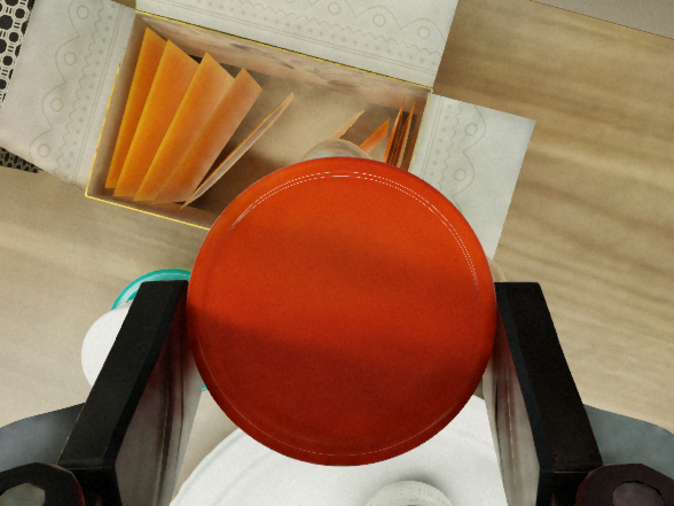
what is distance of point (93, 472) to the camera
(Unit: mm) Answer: About 92mm from the camera.
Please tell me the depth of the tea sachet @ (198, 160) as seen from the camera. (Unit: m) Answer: Maybe 0.326m.
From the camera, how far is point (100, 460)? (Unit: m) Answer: Looks like 0.092m.
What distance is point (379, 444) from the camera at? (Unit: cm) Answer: It's about 11.6cm away.
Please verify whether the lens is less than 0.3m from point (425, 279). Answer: Yep.
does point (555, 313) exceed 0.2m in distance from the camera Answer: Yep.
